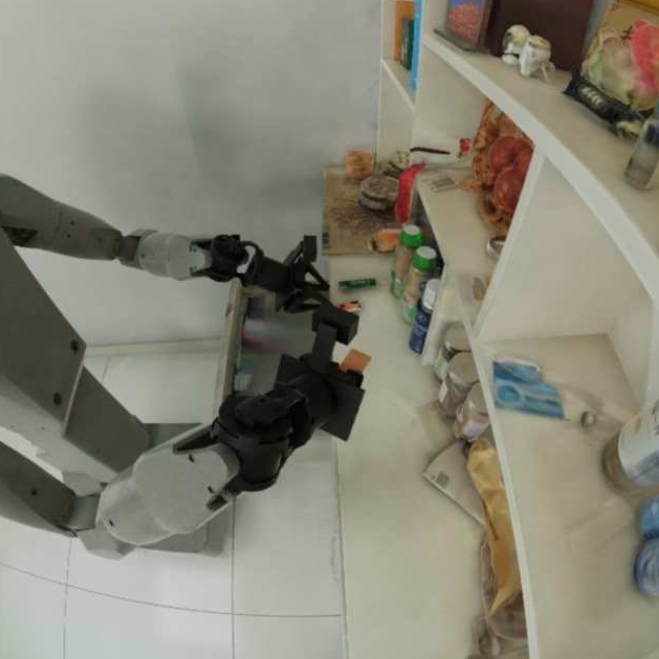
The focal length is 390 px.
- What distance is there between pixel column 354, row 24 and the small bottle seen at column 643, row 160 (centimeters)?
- About 92.7 centimetres apart.
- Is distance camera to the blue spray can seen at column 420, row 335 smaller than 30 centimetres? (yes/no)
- No.
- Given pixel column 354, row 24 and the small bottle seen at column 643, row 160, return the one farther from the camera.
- Pixel column 354, row 24 lies farther out.
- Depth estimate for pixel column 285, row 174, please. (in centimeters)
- Looks like 115.8 centimetres.
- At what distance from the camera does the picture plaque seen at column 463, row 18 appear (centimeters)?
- 38.7 centimetres from the camera.
